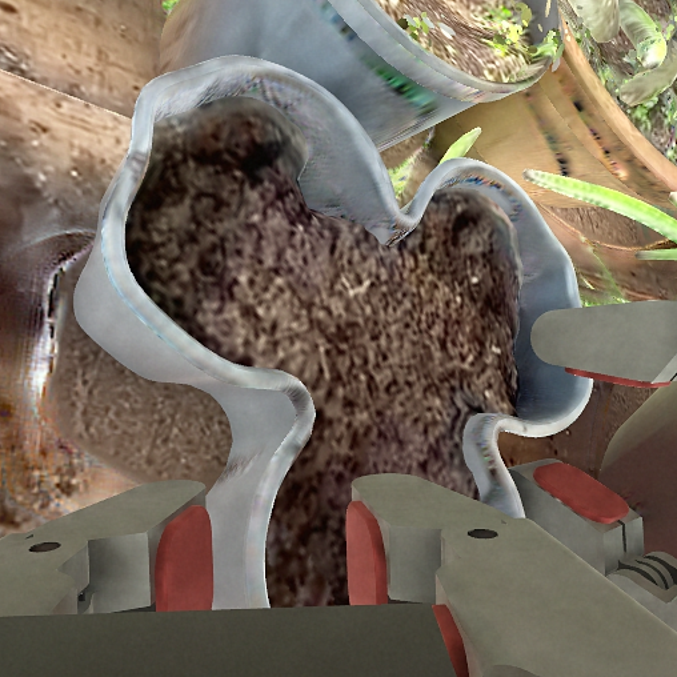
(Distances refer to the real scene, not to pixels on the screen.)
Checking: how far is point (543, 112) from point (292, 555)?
It's about 26.1 cm.
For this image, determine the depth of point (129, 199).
Estimated at 19.2 cm.
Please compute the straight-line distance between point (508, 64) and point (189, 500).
19.3 cm or so.
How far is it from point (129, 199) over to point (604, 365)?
Approximately 16.0 cm.
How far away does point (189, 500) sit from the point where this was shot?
I'd estimate 17.9 cm.
